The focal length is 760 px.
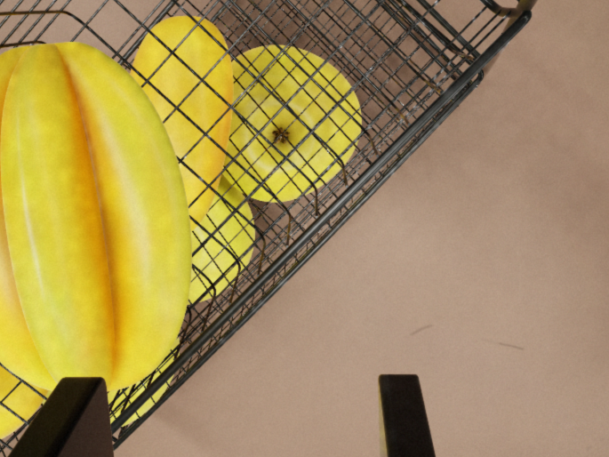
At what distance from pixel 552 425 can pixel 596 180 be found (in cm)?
23.3

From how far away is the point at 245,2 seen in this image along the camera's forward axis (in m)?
0.586

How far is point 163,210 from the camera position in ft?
0.691

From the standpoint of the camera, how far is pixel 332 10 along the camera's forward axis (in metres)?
0.588

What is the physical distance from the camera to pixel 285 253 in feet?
0.732

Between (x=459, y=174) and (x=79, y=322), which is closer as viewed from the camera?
(x=79, y=322)

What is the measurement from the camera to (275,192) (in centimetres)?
52.1

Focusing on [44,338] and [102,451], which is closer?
[102,451]

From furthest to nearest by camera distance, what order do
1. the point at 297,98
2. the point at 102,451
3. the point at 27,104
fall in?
the point at 297,98 → the point at 27,104 → the point at 102,451

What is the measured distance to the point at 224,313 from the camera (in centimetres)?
22.9

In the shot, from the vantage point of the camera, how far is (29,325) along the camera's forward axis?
0.664ft

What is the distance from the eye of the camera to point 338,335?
0.669m

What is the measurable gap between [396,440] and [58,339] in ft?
0.398

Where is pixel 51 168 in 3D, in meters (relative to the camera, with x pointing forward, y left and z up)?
(0.192, 0.063, 0.015)

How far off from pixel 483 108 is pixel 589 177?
4.35 inches

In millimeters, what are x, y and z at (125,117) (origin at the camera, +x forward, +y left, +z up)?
(205, 48, 30)

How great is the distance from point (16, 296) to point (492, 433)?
0.572 meters
